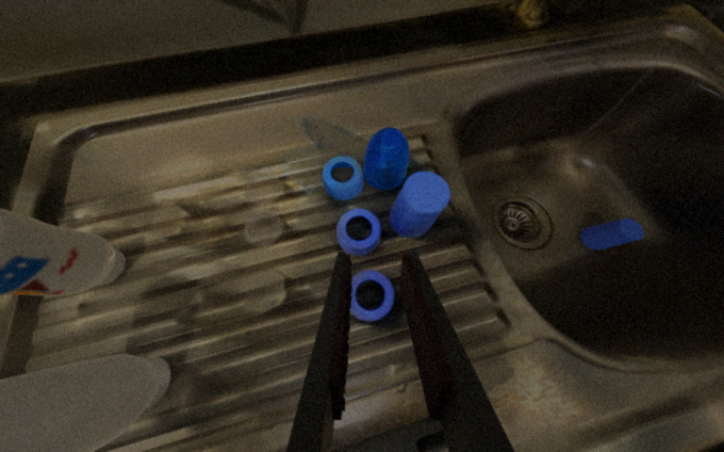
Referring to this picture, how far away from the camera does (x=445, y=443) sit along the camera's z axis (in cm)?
15.0

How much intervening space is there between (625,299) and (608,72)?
0.341 meters

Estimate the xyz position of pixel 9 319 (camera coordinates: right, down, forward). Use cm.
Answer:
(-30.3, 8.1, 18.2)

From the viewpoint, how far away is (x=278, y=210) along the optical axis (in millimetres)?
224

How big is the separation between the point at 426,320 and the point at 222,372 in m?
0.199

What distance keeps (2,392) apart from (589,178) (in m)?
0.728

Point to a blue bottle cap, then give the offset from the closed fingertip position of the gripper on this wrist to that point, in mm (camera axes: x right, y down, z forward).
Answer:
(617,230), offset (400, -15, 235)

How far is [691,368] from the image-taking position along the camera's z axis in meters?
0.180

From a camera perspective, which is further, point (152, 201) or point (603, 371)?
point (152, 201)

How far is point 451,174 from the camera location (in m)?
0.240

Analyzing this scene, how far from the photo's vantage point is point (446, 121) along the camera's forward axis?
266 millimetres

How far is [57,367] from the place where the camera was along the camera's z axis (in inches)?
4.81

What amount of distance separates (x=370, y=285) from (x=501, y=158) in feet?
1.334

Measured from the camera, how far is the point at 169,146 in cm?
25.2

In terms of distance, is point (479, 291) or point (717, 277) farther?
point (717, 277)

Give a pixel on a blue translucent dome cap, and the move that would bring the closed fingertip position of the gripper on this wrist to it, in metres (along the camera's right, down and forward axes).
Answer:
[390,143], offset (0.018, -0.094, 0.084)

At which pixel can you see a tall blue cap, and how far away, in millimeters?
(417, 194), 163 millimeters

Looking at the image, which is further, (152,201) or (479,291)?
(152,201)

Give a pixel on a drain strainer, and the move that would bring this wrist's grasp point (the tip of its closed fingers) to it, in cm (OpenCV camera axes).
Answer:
(520,223), offset (32.8, -2.7, 34.4)

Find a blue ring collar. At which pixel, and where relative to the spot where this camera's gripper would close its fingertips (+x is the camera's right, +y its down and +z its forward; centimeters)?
[387, 285], offset (1.5, 2.9, 7.6)

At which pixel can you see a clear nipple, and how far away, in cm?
(264, 227), 19.9 cm

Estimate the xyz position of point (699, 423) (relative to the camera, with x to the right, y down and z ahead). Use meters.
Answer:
(0.257, 0.151, 0.162)

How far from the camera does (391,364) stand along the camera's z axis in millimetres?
181
